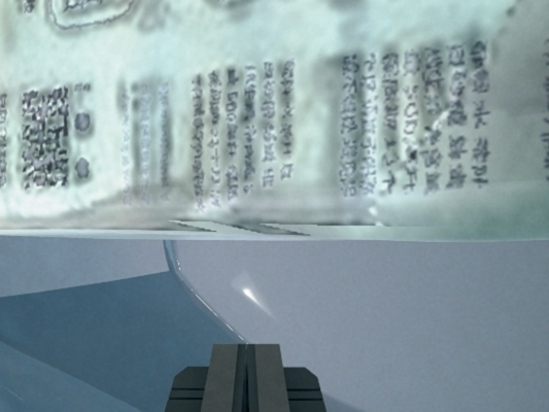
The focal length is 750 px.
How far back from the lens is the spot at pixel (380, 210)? Estimated at 0.162 metres.
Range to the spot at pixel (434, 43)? It's about 0.156 metres away.
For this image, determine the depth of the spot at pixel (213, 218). About 0.187 metres from the camera.
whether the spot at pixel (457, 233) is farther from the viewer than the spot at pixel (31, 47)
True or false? false
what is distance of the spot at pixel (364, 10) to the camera About 0.165 metres.
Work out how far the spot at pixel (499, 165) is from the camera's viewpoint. Somewhere near 0.148 metres.
